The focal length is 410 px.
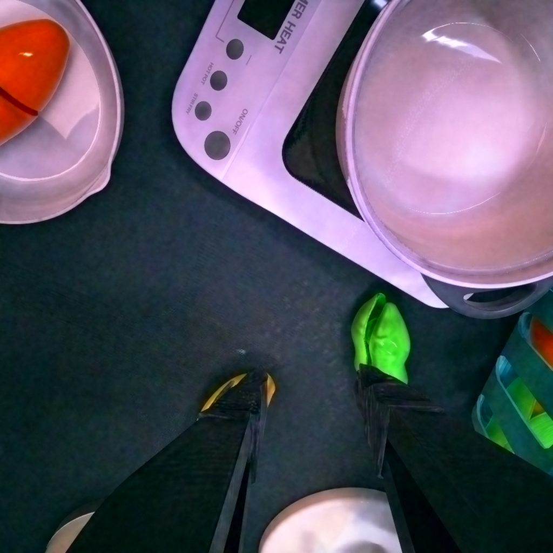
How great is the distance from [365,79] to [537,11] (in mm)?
70

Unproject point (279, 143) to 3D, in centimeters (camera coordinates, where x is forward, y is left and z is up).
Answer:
(18.8, -0.1, 6.1)

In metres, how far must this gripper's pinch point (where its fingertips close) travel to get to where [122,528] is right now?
0.073

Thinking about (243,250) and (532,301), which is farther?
(243,250)

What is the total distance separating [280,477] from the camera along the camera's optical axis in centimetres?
30.5

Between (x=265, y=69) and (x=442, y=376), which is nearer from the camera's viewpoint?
(x=265, y=69)

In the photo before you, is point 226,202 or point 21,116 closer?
point 21,116

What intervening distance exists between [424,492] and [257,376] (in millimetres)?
53

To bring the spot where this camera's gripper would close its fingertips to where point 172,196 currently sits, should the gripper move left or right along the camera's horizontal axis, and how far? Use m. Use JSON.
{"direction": "left", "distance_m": 0.068}

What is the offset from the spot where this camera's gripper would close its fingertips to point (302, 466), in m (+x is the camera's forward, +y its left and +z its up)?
(0.177, -0.009, -0.110)

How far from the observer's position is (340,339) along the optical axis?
266mm

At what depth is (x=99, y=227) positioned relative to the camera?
0.233 metres

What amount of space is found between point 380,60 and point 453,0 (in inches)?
1.34

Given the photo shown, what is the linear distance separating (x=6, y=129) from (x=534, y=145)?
242 mm

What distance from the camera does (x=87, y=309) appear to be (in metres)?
0.251

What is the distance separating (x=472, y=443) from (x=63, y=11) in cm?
23.5

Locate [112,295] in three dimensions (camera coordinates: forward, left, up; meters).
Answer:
(0.248, 0.099, -0.012)

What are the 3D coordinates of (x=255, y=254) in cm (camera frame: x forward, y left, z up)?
(24.3, 1.3, 1.3)

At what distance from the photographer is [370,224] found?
0.144 metres

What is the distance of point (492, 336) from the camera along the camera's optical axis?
26.9 cm

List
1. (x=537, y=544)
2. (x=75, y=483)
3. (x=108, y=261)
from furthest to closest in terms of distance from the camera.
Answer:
1. (x=75, y=483)
2. (x=108, y=261)
3. (x=537, y=544)

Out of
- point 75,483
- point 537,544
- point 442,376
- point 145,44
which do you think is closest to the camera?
point 537,544

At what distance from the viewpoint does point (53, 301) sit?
24.8 cm

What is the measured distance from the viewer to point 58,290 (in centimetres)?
24.6

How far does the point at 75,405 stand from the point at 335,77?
255 mm

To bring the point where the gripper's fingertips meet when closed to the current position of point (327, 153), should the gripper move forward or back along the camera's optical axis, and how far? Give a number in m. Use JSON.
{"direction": "forward", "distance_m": 0.066}

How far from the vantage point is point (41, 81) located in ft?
0.592
